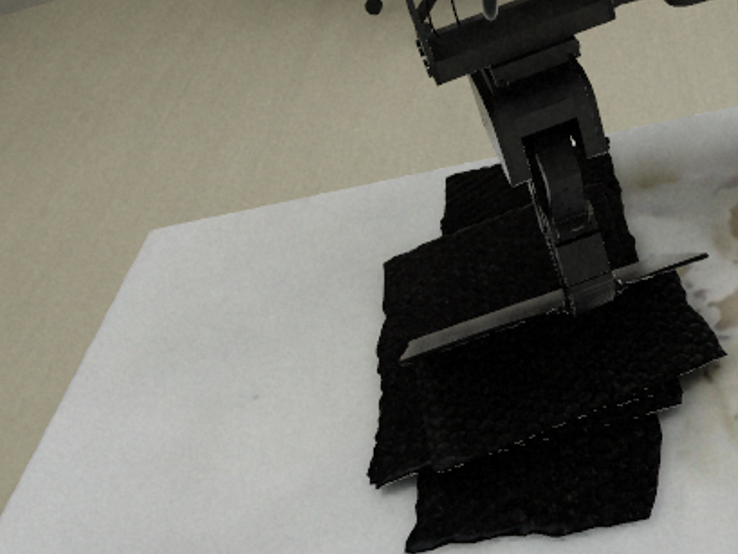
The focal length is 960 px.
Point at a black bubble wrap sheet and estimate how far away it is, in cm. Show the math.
Pixel: (659, 334)
Opposite edges: (422, 408), (695, 312)
Apparent size = √((695 − 422)² + (408 − 312)²) = 289 px
True size ≈ 20.6 cm
Depth = focal length × true size / apparent size = 960 × 20.6 / 289 = 68.4 cm
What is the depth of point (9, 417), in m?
2.107
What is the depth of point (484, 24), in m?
0.485
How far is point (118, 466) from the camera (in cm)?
76.0
